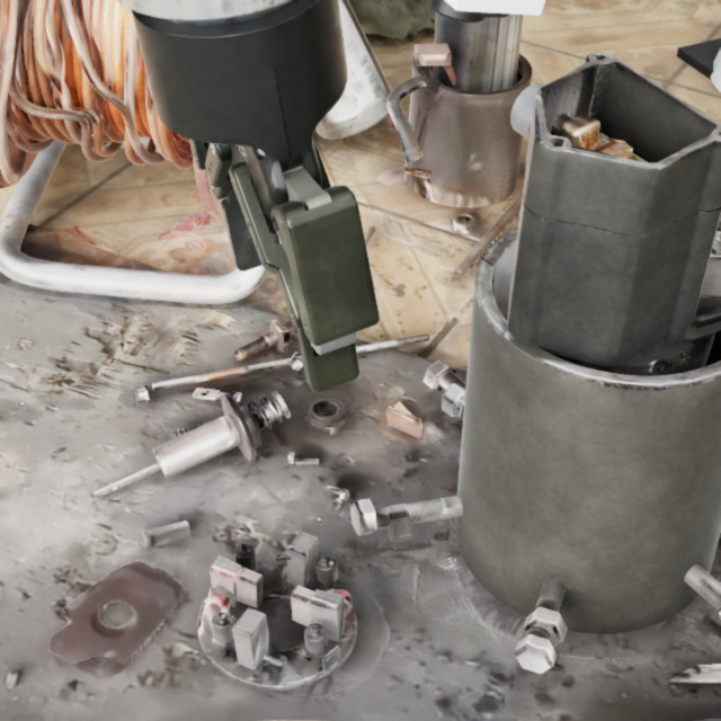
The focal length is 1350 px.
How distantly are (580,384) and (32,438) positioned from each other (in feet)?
1.123

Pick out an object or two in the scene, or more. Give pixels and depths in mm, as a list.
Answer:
- bolt [279, 339]: 830 mm
- brown gasket [82, 614]: 668 mm
- round dark bushing [335, 427]: 773 mm
- brush holder plate [232, 594]: 662 mm
- dark grey cylinder [605, 463]: 598 mm

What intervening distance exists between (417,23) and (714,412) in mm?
677

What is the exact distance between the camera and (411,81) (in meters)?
0.906

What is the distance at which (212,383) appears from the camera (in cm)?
81.0

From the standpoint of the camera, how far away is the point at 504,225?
956mm

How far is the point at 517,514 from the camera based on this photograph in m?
0.640

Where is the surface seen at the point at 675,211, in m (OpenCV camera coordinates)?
(0.127, -0.060, 0.546)

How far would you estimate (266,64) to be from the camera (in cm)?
47.2

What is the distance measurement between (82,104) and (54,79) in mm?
30

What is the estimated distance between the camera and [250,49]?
0.466 meters

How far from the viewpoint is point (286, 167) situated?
0.504 m

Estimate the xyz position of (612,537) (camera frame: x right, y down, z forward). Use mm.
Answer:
(117, 82, 626)

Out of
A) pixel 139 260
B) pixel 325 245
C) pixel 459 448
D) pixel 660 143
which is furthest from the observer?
pixel 139 260

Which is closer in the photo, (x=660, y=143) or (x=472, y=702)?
(x=660, y=143)

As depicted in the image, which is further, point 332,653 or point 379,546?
point 379,546

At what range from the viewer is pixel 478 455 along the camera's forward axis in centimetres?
65.1

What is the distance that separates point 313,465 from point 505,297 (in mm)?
160
